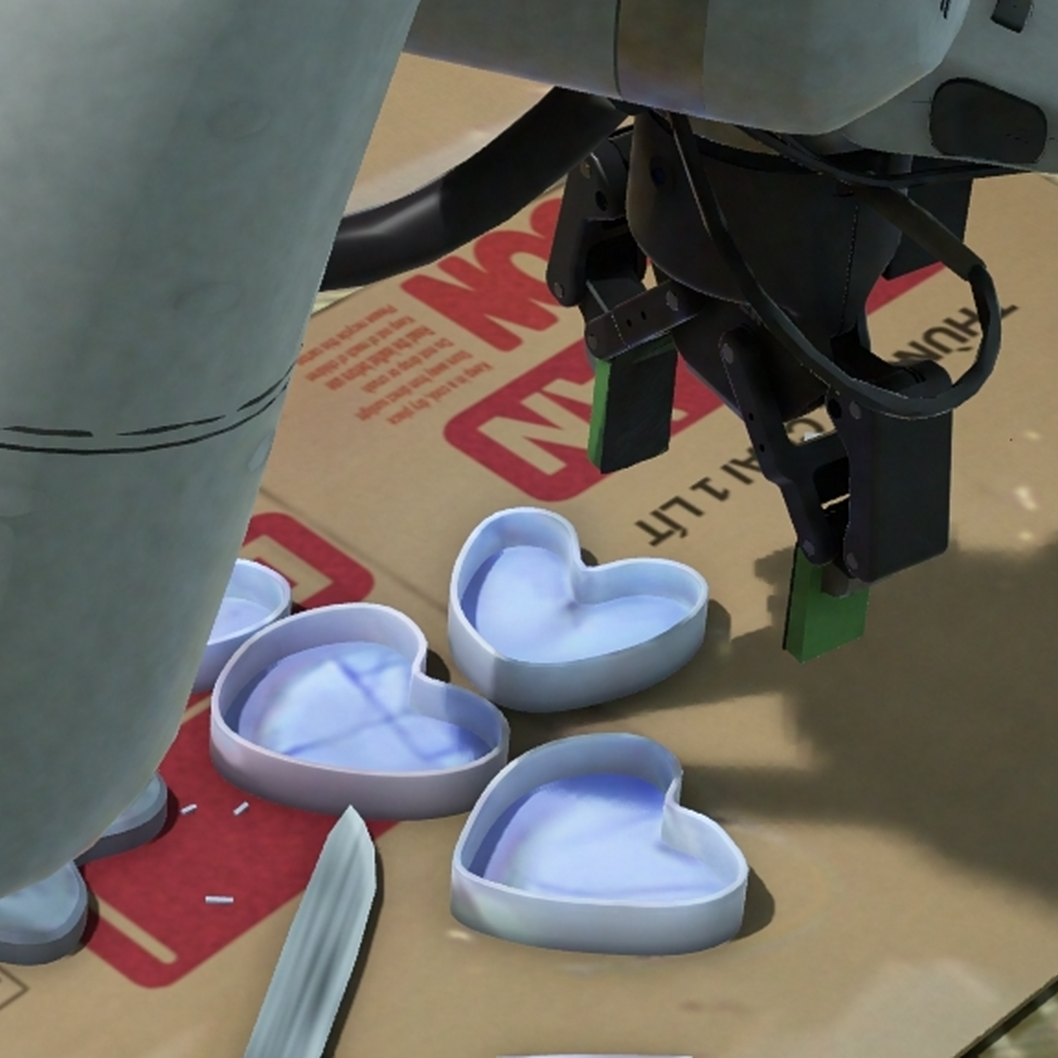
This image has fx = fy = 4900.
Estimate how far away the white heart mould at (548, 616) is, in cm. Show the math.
Real span ≈ 7.5 cm
Opposite edges: (451, 578), (679, 669)
Span in the image = √((679 - 451)² + (669 - 578)²) = 245 px
Distance from the camera = focal length · real span / span in the image = 4900 · 7.5 / 245 = 150.0 cm
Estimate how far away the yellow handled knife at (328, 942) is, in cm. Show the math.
Real span ≈ 2.1 cm
Opposite edges: (290, 929), (357, 953)
Span in the image = √((357 - 290)² + (953 - 929)²) = 71 px
Distance from the camera = focal length · real span / span in the image = 4900 · 2.1 / 71 = 144.9 cm
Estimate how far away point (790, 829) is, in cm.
145.1
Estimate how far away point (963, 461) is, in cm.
159.4
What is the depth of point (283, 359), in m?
0.750
